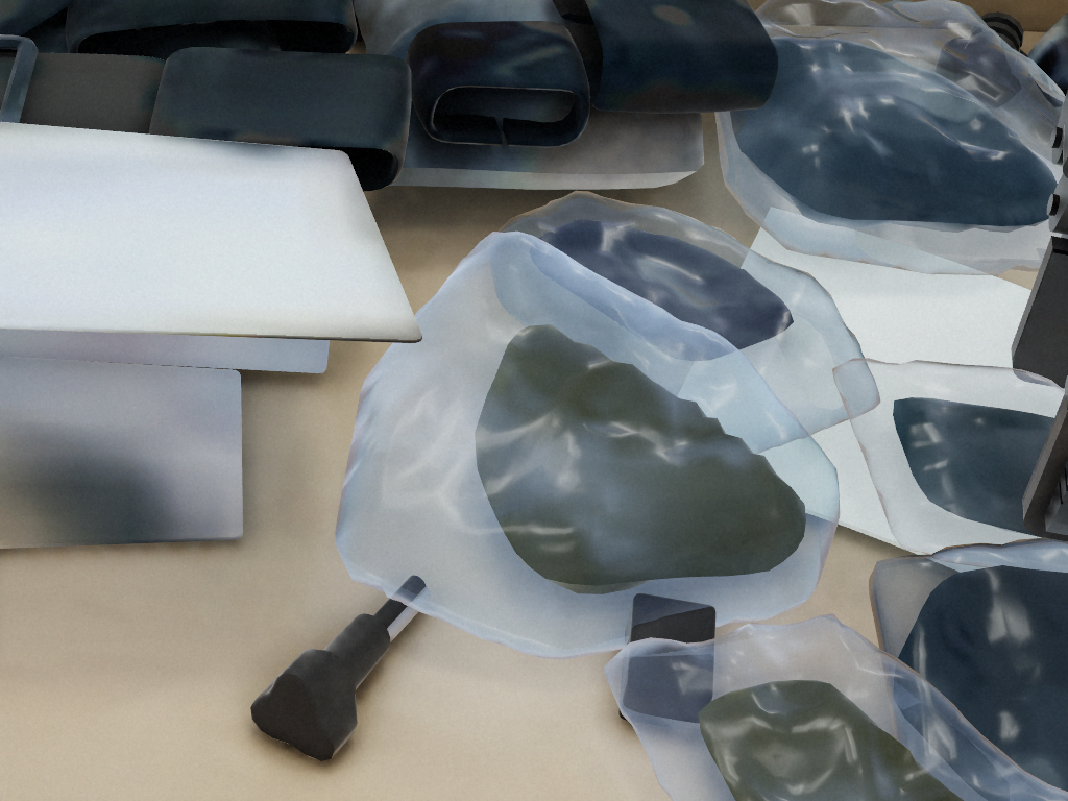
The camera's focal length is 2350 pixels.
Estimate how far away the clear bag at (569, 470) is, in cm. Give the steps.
True size ≈ 10.7 cm
Edge pixels: (370, 371), (812, 592)
Size in pixels = √((812 − 370)² + (592 − 371)²) = 494 px
Distance from the camera = focal length × true size / size in pixels = 2350 × 10.7 / 494 = 50.9 cm
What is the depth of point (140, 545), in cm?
50.5
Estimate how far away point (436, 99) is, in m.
0.566
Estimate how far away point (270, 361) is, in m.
0.547
